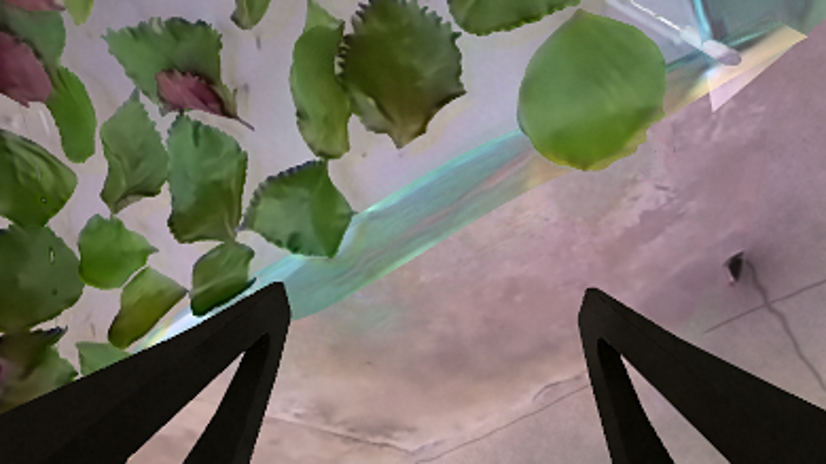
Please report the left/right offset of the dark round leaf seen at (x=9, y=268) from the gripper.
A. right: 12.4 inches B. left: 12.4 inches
B.
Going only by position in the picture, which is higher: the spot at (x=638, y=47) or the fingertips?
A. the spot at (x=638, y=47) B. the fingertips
A.
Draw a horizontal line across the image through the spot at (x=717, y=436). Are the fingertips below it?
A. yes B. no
B.
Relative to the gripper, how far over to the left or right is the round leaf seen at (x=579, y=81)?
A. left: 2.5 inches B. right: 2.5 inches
B.
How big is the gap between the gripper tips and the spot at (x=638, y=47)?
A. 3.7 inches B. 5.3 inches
B.
